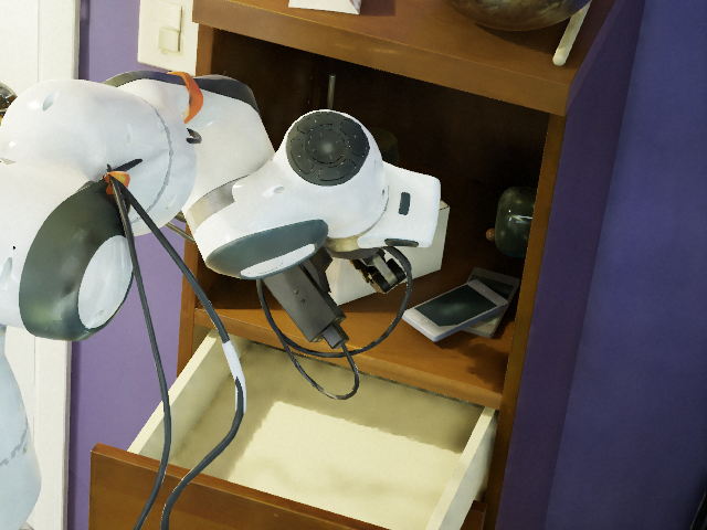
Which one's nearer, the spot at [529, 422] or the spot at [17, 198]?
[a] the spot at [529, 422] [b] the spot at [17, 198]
[b]
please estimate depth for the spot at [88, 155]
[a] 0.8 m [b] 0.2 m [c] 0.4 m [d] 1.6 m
[d]
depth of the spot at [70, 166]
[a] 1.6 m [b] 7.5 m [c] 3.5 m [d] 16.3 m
[a]
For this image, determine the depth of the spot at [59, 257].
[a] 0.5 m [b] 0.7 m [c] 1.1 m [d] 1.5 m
[d]
